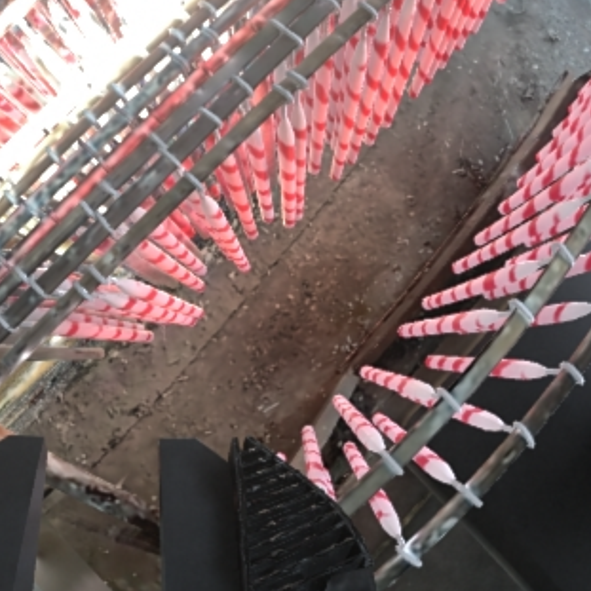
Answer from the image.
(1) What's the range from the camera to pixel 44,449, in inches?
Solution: about 4.9 in
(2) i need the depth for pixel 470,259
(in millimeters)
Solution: about 554 mm
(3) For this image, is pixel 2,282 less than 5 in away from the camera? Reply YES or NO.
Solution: NO
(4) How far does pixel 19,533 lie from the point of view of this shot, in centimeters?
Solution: about 9.6 cm
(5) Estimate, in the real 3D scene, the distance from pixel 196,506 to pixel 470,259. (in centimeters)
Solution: about 49.0 cm
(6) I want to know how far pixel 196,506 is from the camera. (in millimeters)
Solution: about 113 mm
